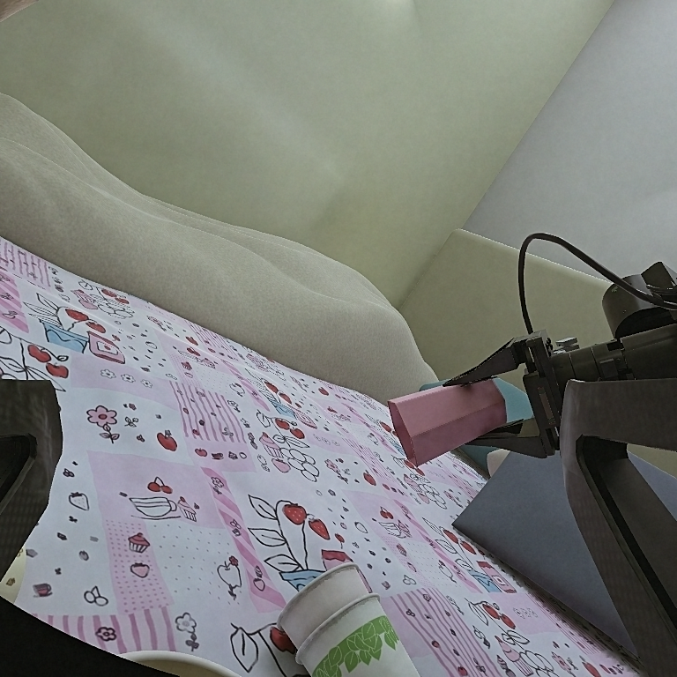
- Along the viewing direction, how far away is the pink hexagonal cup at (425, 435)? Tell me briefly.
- The camera is 459 millimeters from the pink hexagonal cup at (425, 435).
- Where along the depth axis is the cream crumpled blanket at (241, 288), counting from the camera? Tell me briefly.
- About 1096 millimeters from the camera.
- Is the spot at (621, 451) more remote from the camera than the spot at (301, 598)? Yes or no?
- no
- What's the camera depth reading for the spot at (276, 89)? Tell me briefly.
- It's 1721 millimeters away.
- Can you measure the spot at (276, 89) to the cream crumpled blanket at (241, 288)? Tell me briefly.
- 961 millimeters or so.
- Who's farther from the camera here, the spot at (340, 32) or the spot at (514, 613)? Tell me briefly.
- Looks like the spot at (340, 32).
